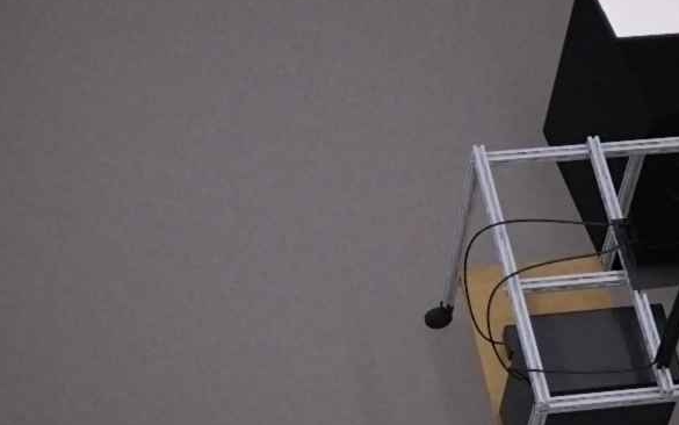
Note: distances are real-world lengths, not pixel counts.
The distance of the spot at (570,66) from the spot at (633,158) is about 1.6ft.
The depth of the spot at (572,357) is 12.9ft.
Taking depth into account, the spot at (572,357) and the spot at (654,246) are 0.8ft apart.
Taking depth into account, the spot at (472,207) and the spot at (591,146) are 0.8ft apart.
